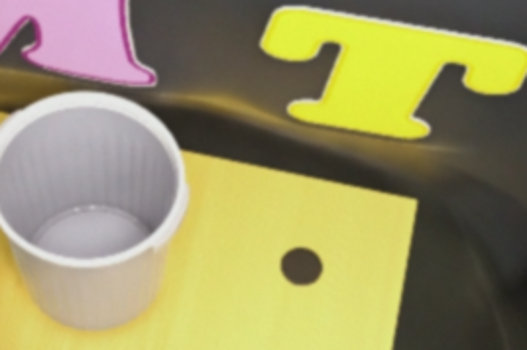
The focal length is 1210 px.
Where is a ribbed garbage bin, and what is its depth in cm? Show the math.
Position in the image: (67, 223)
Edges: (47, 96), (143, 310)
Size in pixels = sqrt((143 - 47)^2 + (310 - 96)^2) = 235 px
Physical size ≈ 31.0 cm
Depth = focal length * physical size / size in pixels = 1210 * 31.0 / 235 = 159.6 cm
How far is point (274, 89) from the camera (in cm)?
138.8
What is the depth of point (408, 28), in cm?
117.7
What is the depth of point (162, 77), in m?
1.41
